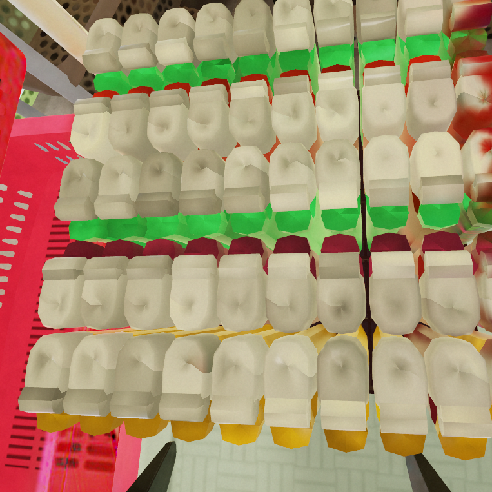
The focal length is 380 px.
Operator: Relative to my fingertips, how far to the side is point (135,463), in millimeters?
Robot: left 150 mm
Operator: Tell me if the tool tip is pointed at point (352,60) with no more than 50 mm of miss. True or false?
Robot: false
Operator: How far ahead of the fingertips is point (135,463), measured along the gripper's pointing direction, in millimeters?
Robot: 198 mm
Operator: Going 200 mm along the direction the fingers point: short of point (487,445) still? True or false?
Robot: false
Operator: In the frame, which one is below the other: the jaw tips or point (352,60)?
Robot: the jaw tips
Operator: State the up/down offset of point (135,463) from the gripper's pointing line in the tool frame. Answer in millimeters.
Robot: down 224 mm
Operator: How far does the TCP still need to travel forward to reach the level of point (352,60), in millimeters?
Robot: 33 mm
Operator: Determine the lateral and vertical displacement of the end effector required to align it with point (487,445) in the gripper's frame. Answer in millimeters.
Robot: right 108 mm, then down 90 mm
